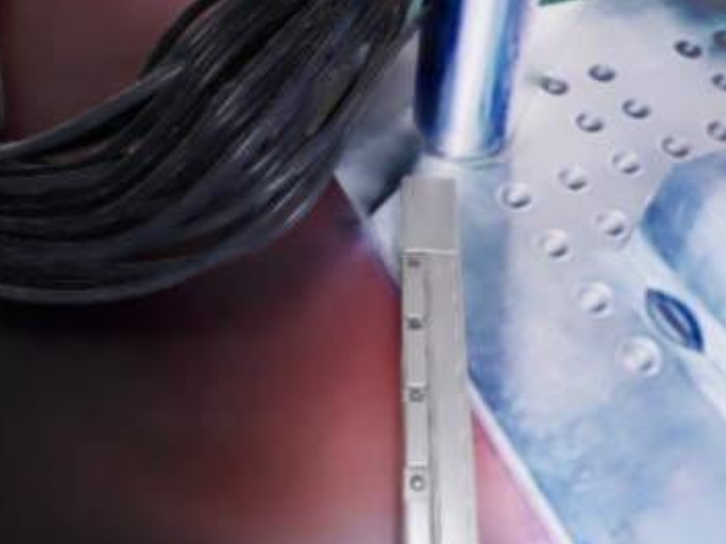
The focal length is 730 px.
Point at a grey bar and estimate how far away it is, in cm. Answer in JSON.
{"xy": [432, 270], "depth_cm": 22.0}
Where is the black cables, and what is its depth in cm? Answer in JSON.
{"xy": [199, 62], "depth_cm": 18.0}
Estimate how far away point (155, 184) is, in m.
0.19
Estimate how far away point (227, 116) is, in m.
0.19
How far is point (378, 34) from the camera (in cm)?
22.7
